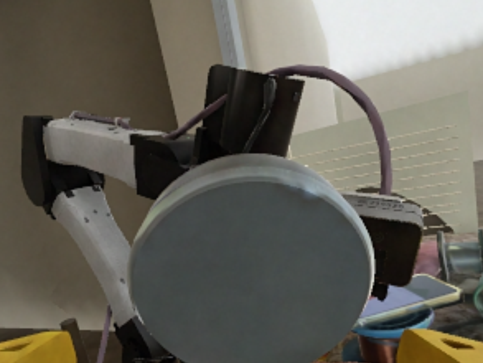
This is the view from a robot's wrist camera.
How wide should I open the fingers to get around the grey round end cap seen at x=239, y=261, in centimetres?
Somewhere near 7.7 cm.
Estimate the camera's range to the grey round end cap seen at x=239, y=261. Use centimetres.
Around 9.7 cm.
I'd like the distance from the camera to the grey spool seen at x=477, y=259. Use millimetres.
About 593 mm from the camera.
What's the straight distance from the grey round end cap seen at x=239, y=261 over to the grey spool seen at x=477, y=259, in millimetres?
It's about 672 mm.
